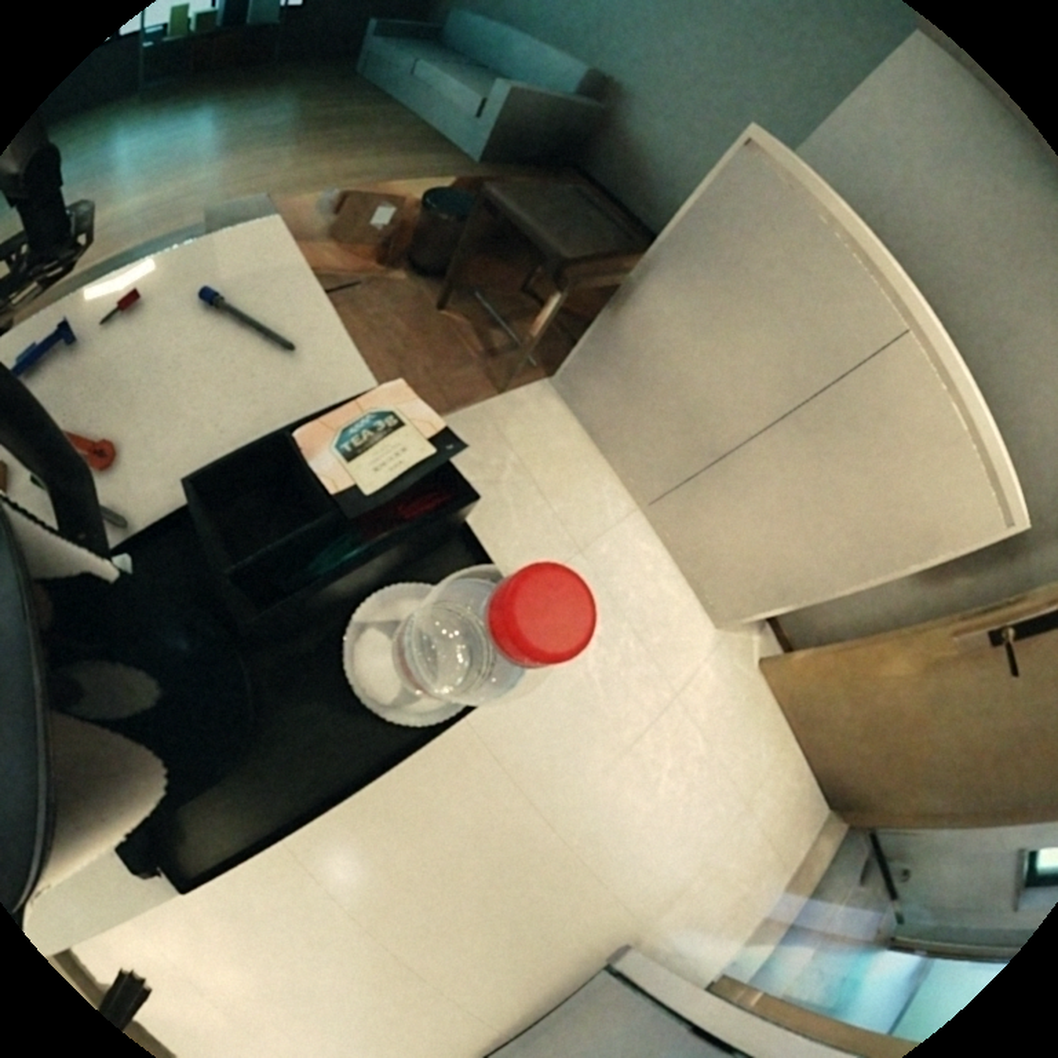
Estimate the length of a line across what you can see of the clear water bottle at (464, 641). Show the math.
Actual size ≈ 5.6 cm
Endpoints: (442, 581), (488, 706)
Apparent size = sqrt((488 - 442)^2 + (706 - 581)^2) = 133 px
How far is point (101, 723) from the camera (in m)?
0.073
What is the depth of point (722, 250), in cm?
88.8
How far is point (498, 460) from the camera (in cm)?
141.7
